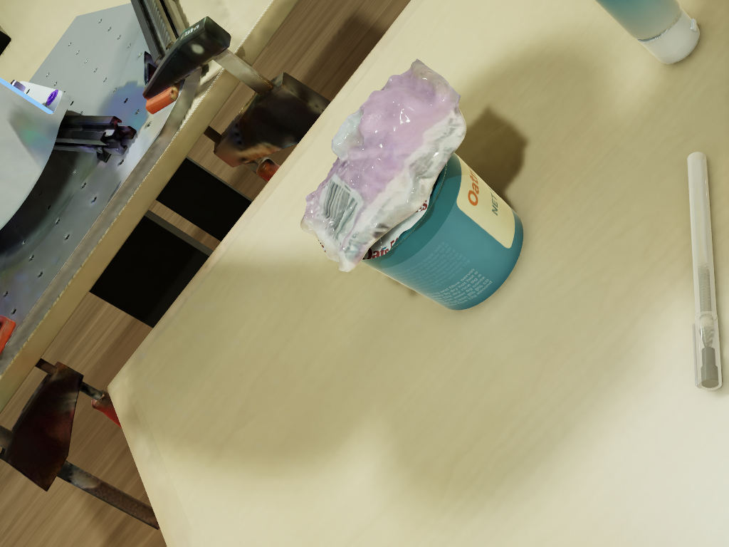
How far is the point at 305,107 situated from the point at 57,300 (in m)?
0.27

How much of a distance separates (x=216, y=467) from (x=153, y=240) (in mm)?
395

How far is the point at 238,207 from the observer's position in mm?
2278

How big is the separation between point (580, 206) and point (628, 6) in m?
0.12

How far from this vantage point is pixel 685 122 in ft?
2.31

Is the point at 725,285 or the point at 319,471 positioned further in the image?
the point at 319,471

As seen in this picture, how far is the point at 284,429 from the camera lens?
0.84m

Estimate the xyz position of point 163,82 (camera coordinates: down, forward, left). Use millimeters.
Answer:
(-160, 1076, 169)

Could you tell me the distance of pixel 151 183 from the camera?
1079mm

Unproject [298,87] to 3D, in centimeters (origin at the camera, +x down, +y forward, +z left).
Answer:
(-15.7, 107.6, 5.5)

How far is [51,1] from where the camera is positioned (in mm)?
1535

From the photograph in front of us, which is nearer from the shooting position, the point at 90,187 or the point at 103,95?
the point at 90,187

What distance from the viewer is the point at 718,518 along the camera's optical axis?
0.56 metres

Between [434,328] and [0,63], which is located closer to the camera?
[434,328]

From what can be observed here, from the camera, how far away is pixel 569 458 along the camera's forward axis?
0.64 m

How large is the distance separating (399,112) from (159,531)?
5.913 feet

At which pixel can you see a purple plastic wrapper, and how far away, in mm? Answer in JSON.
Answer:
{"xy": [379, 152], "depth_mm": 690}

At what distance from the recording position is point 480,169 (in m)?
0.82
